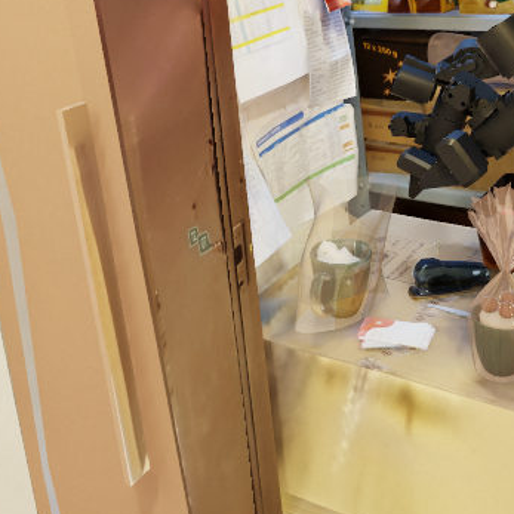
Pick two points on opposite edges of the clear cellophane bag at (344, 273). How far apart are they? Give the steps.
True span ≈ 22.8 cm
Endpoints: (340, 328), (352, 178)
Span in pixels = √((352 − 340)² + (328 − 178)²) = 150 px
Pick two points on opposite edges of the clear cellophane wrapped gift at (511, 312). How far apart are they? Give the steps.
True span ≈ 25.7 cm
Endpoints: (511, 188), (511, 382)
Span in pixels = 382 − 188 = 194 px
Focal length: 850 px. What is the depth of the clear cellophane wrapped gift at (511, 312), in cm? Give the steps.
Distance = focal length × true span / span in pixels = 850 × 25.7 / 194 = 112.6 cm
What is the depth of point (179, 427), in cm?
99.5
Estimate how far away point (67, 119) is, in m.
0.826
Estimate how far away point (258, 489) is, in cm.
115.5
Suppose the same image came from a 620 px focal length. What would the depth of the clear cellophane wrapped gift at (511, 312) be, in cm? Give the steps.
Distance = focal length × true span / span in pixels = 620 × 25.7 / 194 = 82.1 cm
